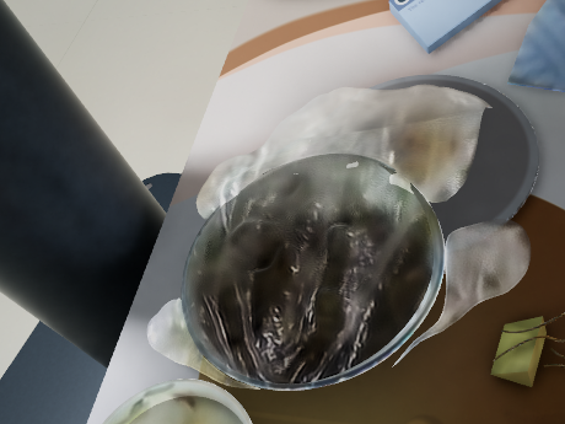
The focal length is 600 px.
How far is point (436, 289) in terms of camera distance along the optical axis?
0.349 m

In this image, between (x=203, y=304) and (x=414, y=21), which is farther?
(x=414, y=21)

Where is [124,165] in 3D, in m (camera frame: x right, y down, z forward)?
(-0.134, -0.040, 0.520)

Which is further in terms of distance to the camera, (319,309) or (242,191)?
(242,191)

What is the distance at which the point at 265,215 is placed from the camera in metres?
0.416

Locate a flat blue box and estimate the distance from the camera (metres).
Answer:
(424, 14), 0.571 metres

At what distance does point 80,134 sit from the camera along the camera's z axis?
0.453 m

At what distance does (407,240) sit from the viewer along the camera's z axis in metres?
0.376

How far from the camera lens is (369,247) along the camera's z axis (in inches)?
14.89

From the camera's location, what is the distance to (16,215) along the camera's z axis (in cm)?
42.7

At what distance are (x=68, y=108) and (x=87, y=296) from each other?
160mm

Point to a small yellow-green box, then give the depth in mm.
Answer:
(515, 364), 356 mm

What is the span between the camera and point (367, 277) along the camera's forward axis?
0.368 meters

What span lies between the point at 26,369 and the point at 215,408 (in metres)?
0.574

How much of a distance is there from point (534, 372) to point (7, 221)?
36.4 cm

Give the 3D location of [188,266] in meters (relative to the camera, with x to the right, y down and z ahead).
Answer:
(-0.065, 0.038, 0.421)

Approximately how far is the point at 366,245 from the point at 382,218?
0.021 metres

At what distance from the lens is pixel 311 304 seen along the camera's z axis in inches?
13.98

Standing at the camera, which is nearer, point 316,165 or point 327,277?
point 327,277
